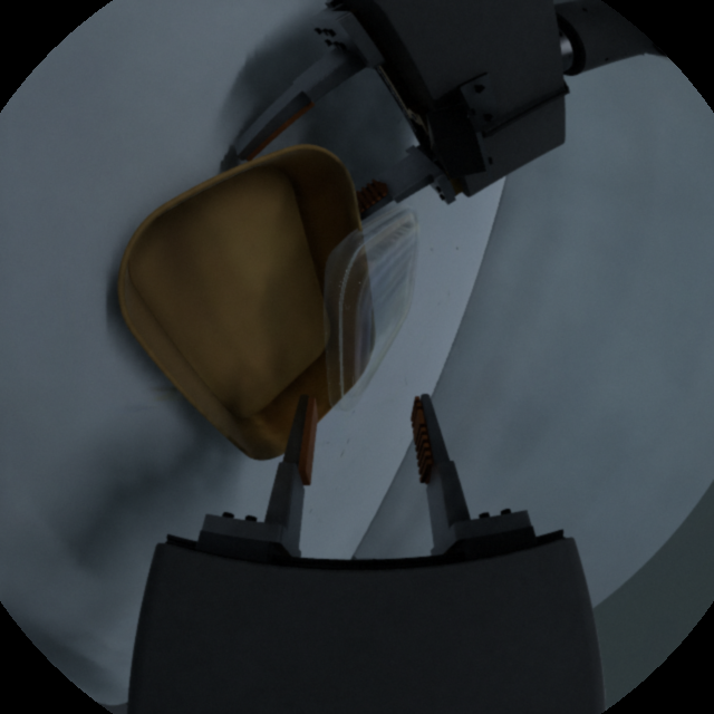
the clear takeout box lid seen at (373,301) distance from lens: 17 cm
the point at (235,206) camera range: 13 cm
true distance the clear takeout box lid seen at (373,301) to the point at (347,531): 56 cm
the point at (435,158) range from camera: 10 cm
